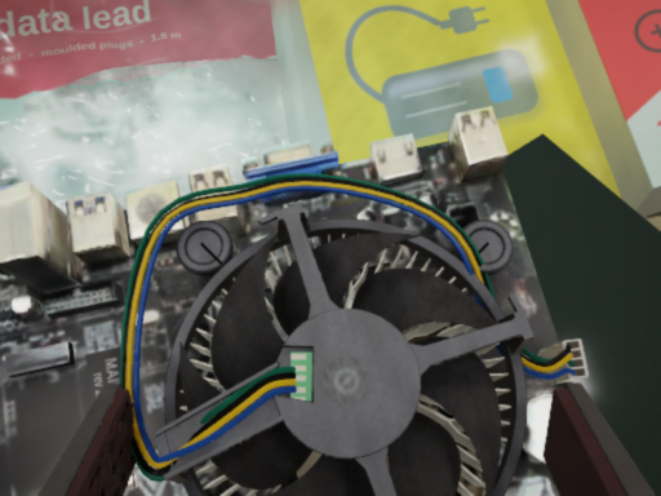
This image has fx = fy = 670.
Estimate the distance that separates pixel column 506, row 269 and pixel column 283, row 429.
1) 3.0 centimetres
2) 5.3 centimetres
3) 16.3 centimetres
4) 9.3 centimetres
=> 4)
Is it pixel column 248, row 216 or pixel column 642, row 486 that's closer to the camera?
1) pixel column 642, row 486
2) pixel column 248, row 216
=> 1)
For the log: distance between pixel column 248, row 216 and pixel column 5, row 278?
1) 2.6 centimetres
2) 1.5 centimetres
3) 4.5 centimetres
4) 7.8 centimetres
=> 4)
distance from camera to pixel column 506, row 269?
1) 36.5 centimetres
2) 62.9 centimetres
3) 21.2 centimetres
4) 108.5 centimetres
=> 3)
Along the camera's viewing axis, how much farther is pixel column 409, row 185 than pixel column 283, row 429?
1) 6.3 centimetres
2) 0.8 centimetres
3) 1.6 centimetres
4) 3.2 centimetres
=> 1)
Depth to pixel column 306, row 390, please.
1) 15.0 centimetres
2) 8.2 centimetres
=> 1)
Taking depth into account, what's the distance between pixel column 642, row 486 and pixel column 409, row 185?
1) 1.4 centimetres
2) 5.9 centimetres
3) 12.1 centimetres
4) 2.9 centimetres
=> 3)
